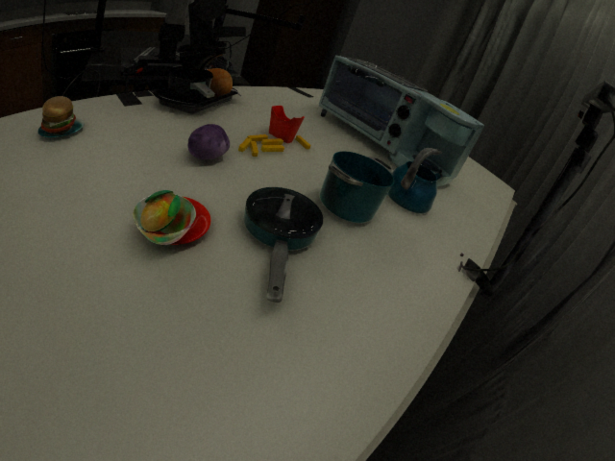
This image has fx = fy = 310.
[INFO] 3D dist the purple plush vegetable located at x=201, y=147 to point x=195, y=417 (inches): 16.1
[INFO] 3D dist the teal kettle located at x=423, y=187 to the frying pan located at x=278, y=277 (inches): 15.5
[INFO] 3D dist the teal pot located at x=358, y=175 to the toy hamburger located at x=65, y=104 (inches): 23.6
